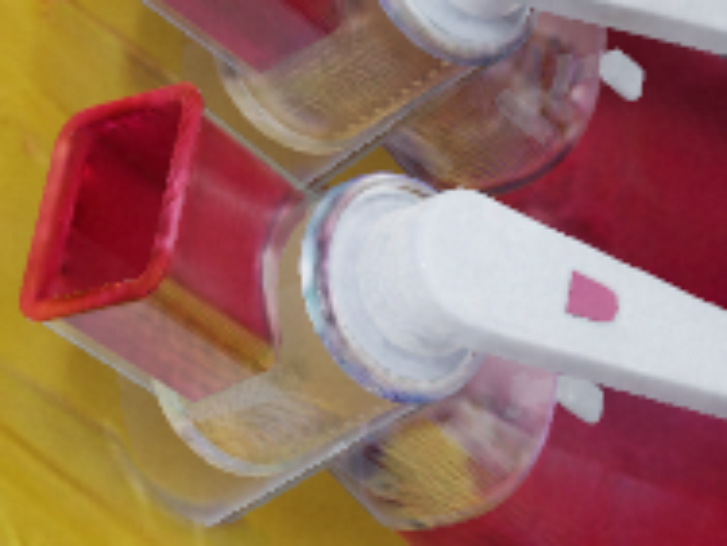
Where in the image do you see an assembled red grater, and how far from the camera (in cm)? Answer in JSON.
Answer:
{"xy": [446, 365], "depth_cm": 113.8}

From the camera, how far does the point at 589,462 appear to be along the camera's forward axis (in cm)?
118.5

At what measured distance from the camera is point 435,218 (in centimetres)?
111.0

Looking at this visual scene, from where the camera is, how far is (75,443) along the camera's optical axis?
1.189 meters

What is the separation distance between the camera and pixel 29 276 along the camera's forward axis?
1129 millimetres

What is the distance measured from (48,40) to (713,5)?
204 millimetres

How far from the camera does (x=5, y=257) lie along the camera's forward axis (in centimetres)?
118.2

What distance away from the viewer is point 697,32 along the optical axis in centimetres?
119.0

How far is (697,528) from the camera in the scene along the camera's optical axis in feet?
3.959

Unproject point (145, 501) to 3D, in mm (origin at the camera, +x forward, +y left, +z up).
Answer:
(1208, 67, -70)

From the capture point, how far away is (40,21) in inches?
47.78

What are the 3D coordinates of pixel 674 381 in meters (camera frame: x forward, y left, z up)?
(1.133, -0.089, -0.031)
